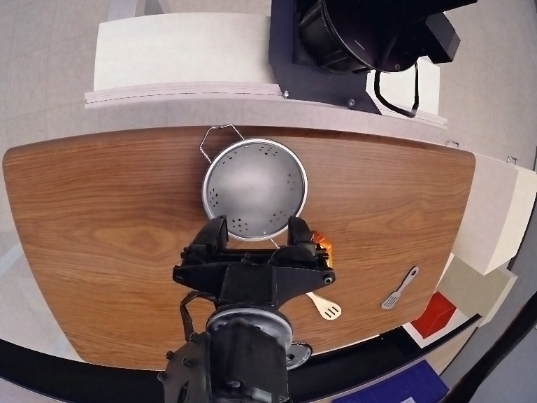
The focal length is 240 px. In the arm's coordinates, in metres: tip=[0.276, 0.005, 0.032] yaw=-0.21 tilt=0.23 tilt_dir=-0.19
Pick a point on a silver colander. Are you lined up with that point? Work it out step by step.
Silver colander: pixel (264, 194)
Where the gripper would land: (248, 208)
Error right in the picture: about 0.018 m
Error up in the picture: about 0.012 m
Picture right, in the arm's axes = (cos(yaw), sin(yaw)) = (cos(-0.21), sin(-0.21)) = (0.978, -0.208)
Picture up, in the arm's axes = (-sin(yaw), cos(yaw)) = (0.208, 0.978)
Move = error right * picture right + error up * picture up = 0.018 * (0.978, -0.208) + 0.012 * (0.208, 0.978) = (0.020, 0.008) m
New position = tip + move = (0.276, 0.005) + (0.020, 0.008) = (0.296, 0.013) m
Distance to move = sqrt(0.020^2 + 0.008^2) = 0.022 m
Lined up (within 0.02 m)? 0.022 >= 0.02, so no
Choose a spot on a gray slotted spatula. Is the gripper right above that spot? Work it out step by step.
Gray slotted spatula: pixel (409, 277)
Where the gripper would land: (248, 208)
Error right in the picture: about 0.286 m
Error up in the picture: about -0.169 m
Picture right, in the arm's axes = (cos(yaw), sin(yaw)) = (cos(-0.21), sin(-0.21)) = (0.978, -0.208)
Picture up, in the arm's axes = (-sin(yaw), cos(yaw)) = (0.208, 0.978)
Move = error right * picture right + error up * picture up = 0.286 * (0.978, -0.208) + (-0.169) * (0.208, 0.978) = (0.245, -0.225) m
New position = tip + move = (0.276, 0.005) + (0.245, -0.225) = (0.521, -0.220) m
Distance to move = sqrt(0.245^2 + (-0.225)^2) = 0.333 m
Lined up (within 0.02 m)? 0.333 >= 0.02, so no
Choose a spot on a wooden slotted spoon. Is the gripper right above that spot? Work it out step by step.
Wooden slotted spoon: pixel (322, 302)
Where the gripper would land: (248, 208)
Error right in the picture: about 0.105 m
Error up in the picture: about -0.166 m
Picture right, in the arm's axes = (cos(yaw), sin(yaw)) = (cos(-0.21), sin(-0.21)) = (0.978, -0.208)
Picture up, in the arm's axes = (-sin(yaw), cos(yaw)) = (0.208, 0.978)
Move = error right * picture right + error up * picture up = 0.105 * (0.978, -0.208) + (-0.166) * (0.208, 0.978) = (0.068, -0.184) m
New position = tip + move = (0.276, 0.005) + (0.068, -0.184) = (0.344, -0.179) m
Distance to move = sqrt(0.068^2 + (-0.184)^2) = 0.196 m
Lined up (within 0.02 m)? 0.196 >= 0.02, so no
